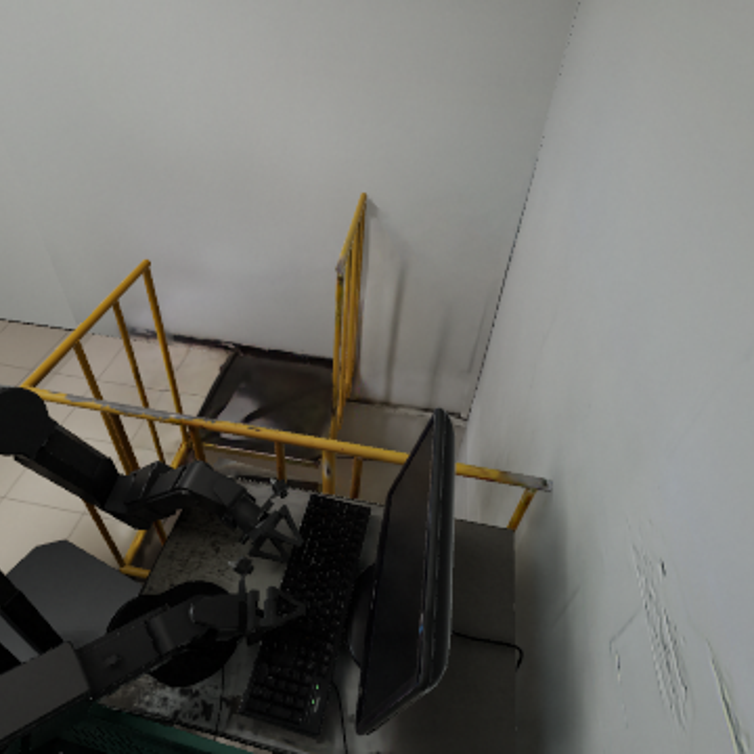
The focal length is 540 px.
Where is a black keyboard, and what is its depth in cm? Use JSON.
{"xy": [315, 581], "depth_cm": 104.9}
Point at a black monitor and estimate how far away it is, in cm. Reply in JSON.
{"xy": [398, 673], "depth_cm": 71.8}
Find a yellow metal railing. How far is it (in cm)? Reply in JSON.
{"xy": [193, 422], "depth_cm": 121.8}
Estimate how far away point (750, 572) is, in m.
0.471
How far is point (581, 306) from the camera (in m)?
1.097
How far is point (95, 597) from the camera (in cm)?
158.6
